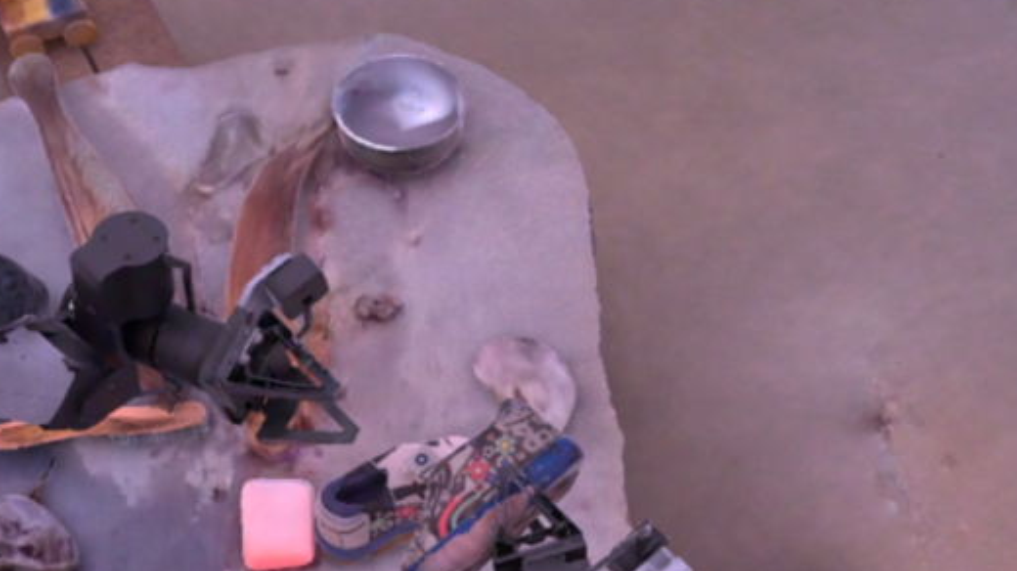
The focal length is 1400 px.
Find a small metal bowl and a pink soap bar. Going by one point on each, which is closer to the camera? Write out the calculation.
Small metal bowl: at (399, 102), depth ≈ 153.8 cm
Pink soap bar: at (265, 534), depth ≈ 123.0 cm
Comparison: 123.0 < 153.8
Closer: pink soap bar
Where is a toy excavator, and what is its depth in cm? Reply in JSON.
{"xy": [61, 8], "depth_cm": 181.5}
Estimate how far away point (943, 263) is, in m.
1.804
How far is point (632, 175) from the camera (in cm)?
190.6
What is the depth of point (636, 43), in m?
2.041
